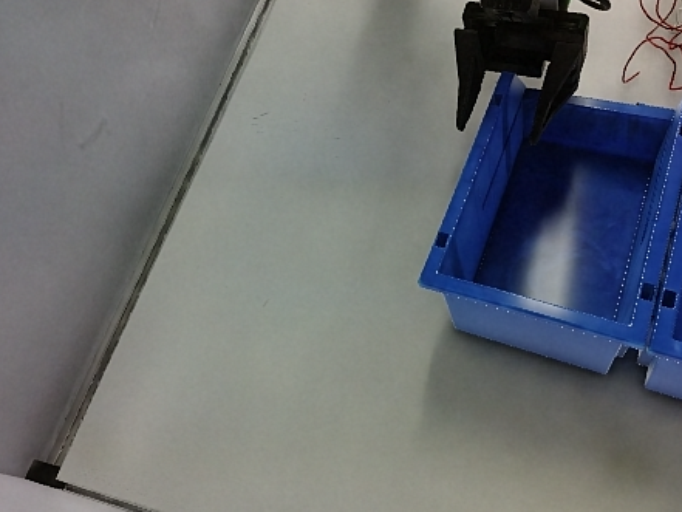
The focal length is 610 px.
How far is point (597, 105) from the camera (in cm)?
53.9
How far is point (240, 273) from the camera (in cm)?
60.8
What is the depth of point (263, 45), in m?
0.763
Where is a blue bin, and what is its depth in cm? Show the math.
Location: (551, 262)
Endpoints: (523, 349), (580, 95)
Apparent span = √((580 - 523)² + (349 - 95)²) = 260 px
True span ≈ 23.2 cm
Distance from the camera = focal length × true span / apparent span = 610 × 23.2 / 260 = 54.4 cm
